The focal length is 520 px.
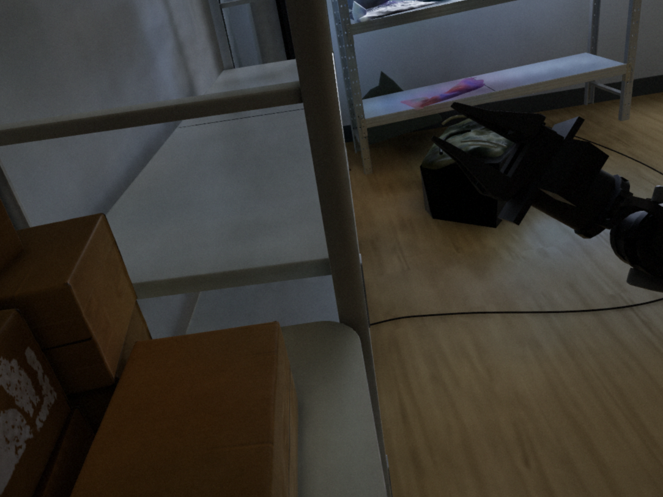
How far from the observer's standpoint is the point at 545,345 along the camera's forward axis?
61.51 inches

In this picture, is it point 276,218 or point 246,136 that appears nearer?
point 276,218

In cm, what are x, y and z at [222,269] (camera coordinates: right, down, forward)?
(-13.3, 2.5, 63.2)

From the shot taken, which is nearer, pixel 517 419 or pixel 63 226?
pixel 63 226

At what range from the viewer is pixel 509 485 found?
119.5 cm

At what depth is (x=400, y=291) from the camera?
6.215 feet

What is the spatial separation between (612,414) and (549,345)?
0.277m

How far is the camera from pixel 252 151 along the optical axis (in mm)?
1006

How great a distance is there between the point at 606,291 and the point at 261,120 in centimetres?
127.7

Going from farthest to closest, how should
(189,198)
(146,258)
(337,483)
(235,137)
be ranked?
(235,137)
(189,198)
(146,258)
(337,483)

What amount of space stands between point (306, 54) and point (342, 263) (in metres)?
0.220

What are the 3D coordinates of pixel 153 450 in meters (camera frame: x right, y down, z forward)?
(-0.121, 0.137, 0.351)

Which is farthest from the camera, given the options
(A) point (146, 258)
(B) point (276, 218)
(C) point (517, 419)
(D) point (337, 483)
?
(C) point (517, 419)

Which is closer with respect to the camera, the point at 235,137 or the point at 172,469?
the point at 172,469

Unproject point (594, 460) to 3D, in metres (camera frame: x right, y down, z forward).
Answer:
(0.609, 0.491, 1.219)

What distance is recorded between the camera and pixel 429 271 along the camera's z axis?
6.496 feet

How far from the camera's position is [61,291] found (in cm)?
36.9

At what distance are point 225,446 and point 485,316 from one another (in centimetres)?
148.5

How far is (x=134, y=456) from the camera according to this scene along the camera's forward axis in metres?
0.349

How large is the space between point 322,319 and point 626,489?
30.06 inches

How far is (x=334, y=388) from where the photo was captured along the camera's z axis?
51.8 cm

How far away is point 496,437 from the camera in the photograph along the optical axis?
1309 mm

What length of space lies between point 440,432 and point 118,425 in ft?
3.657
